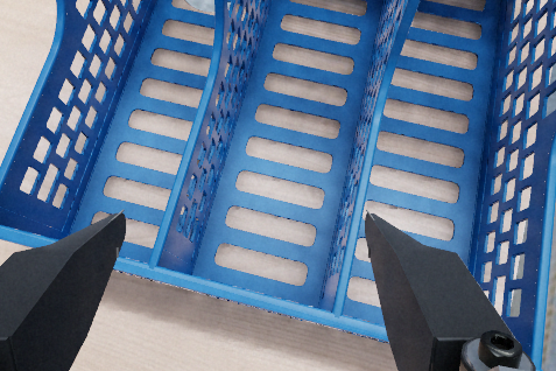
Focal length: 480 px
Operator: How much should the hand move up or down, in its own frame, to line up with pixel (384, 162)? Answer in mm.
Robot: Move 49 millimetres down.
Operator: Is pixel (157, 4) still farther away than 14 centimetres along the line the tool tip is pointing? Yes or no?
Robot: yes
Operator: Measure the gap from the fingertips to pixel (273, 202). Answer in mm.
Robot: Approximately 170 millimetres.
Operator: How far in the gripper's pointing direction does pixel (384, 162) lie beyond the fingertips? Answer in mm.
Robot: Close to 170 millimetres.
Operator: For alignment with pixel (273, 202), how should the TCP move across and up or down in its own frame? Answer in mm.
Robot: It's 10 millimetres right and 70 millimetres down.
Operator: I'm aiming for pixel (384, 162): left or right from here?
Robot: Right, as far as I can tell.
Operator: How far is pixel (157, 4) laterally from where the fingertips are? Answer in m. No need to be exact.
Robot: 0.07 metres left to line up with pixel (157, 4).
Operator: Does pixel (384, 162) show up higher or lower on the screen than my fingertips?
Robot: In the image, pixel (384, 162) appears higher than the fingertips.
